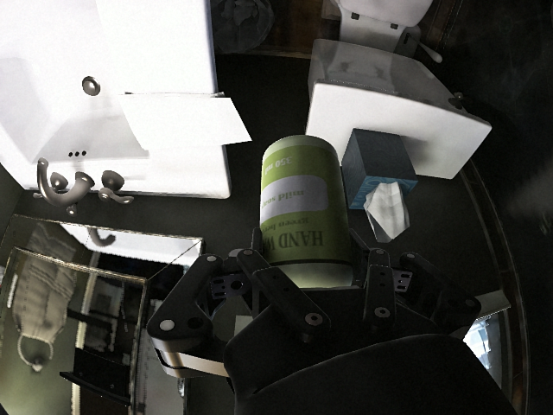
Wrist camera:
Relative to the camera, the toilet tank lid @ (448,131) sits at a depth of 42.8 centimeters.
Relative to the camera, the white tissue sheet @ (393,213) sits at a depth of 38.7 centimeters.
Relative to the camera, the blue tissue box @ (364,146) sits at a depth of 42.6 centimeters.
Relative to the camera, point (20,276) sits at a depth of 33.2 centimeters.
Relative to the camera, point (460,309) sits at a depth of 7.3 centimeters.
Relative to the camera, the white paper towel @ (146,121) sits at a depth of 31.8 centimeters.
